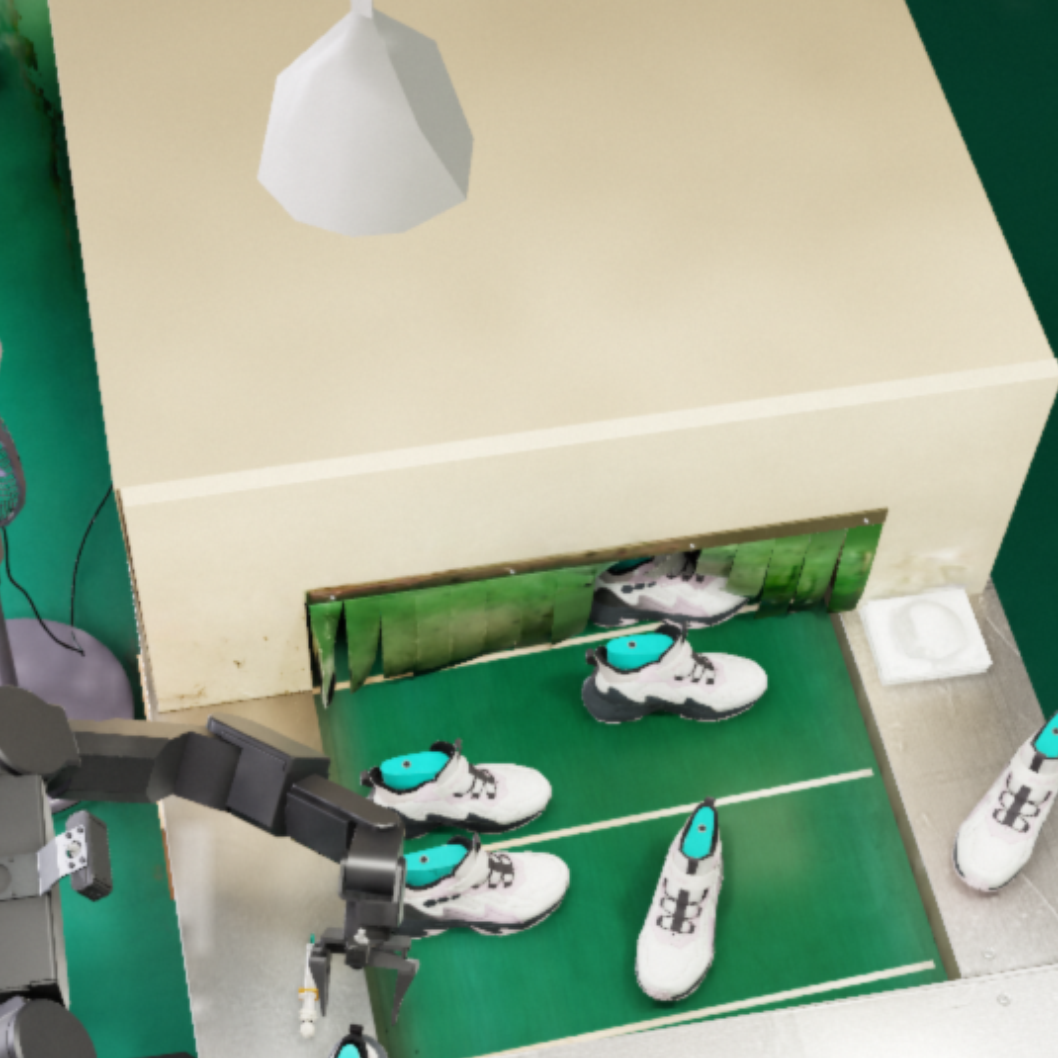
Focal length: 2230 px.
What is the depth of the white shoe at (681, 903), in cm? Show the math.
Physical size ≈ 25.8 cm
Edge pixels: (669, 1000), (693, 810)
Size in pixels = √((693 − 669)² + (1000 − 810)²) = 192 px
Distance = focal length × physical size / size in pixels = 2230 × 25.8 / 192 = 299.7 cm
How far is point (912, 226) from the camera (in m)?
3.009
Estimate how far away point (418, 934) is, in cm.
303.8
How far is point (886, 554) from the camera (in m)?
3.156
